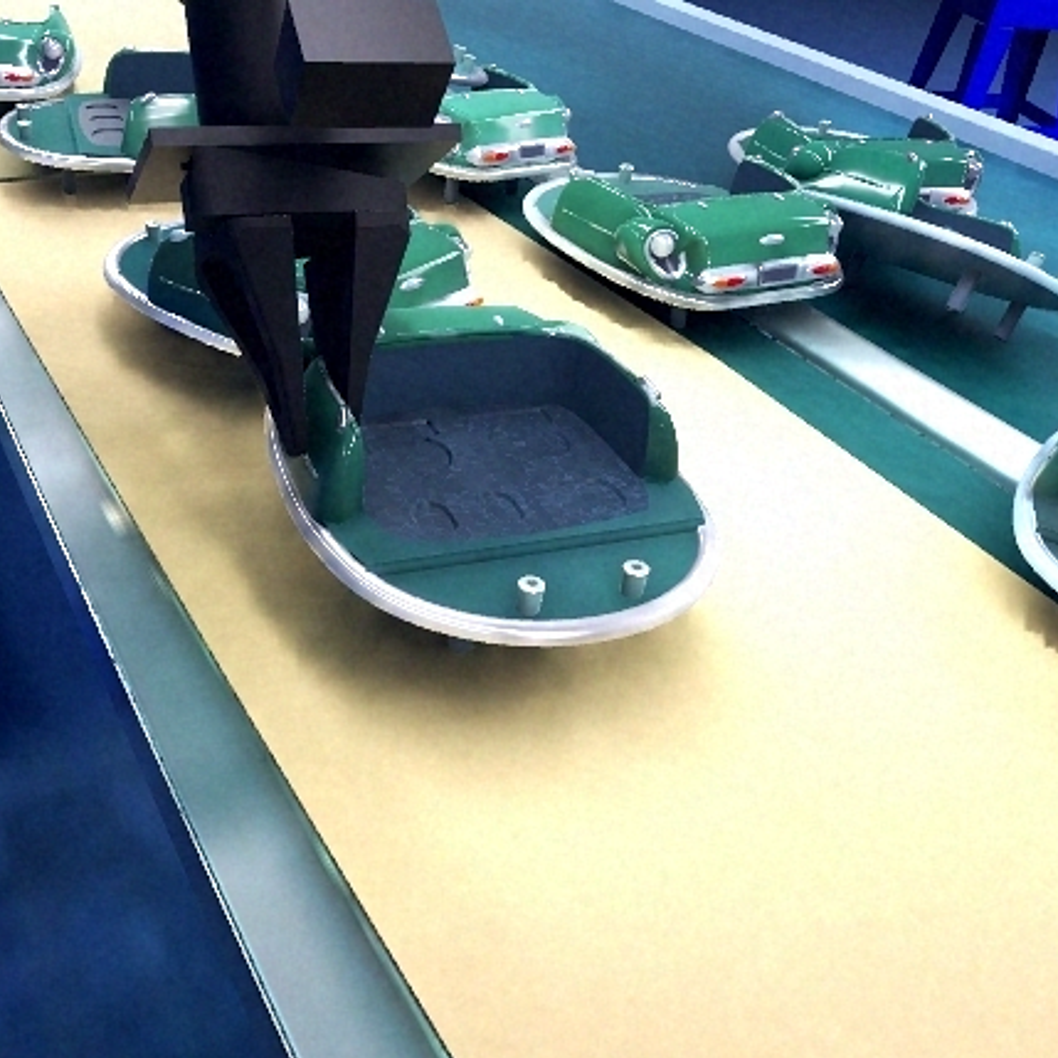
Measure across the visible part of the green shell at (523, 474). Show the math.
Physical size ≈ 14.3 cm
Endpoints: (279, 490), (677, 464)
Size in pixels = √((677 − 279)² + (490 − 464)²) = 399 px
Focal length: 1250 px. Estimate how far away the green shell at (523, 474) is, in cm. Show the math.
Depth = focal length × physical size ÷ size in pixels = 1250 × 14.3 ÷ 399 = 44.8 cm
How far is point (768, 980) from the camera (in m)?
0.337
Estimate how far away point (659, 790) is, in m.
0.393
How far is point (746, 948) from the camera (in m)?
0.345
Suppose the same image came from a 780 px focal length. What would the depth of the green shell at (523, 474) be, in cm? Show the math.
Depth = focal length × physical size ÷ size in pixels = 780 × 14.3 ÷ 399 = 28.0 cm
